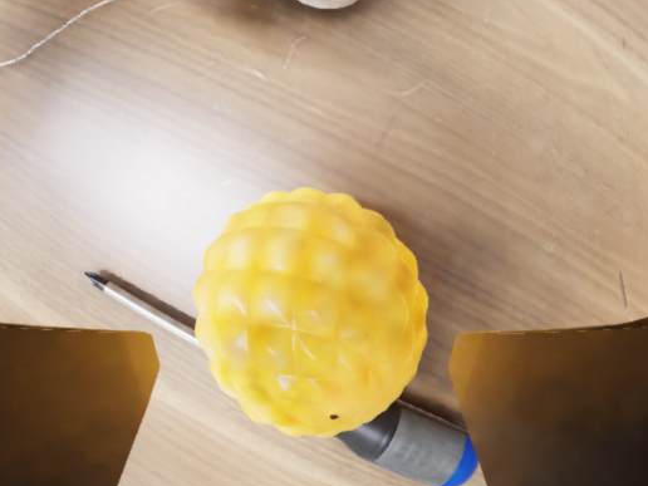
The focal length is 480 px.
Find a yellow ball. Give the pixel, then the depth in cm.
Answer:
(314,286), 13.9 cm

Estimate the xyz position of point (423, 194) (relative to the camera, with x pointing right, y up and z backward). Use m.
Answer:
(0.047, 0.023, -0.222)

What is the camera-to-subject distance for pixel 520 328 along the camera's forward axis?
0.229m

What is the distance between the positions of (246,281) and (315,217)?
31 mm

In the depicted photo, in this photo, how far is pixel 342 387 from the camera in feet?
0.458

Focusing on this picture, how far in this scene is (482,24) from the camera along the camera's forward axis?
0.214m

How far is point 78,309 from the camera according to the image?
8.80 inches

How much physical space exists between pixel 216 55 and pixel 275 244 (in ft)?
0.392

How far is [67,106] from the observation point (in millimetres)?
214

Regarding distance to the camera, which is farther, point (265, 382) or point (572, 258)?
point (572, 258)

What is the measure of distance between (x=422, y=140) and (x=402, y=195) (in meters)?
0.028

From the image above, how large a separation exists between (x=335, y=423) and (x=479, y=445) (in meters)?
0.064

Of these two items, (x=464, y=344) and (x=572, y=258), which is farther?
(x=572, y=258)

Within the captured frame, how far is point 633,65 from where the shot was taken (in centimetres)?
21.7

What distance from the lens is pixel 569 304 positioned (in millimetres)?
228

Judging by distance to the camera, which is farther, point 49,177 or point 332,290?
point 49,177

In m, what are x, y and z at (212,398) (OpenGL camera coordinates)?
(-0.056, -0.080, -0.229)

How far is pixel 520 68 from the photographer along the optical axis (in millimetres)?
217
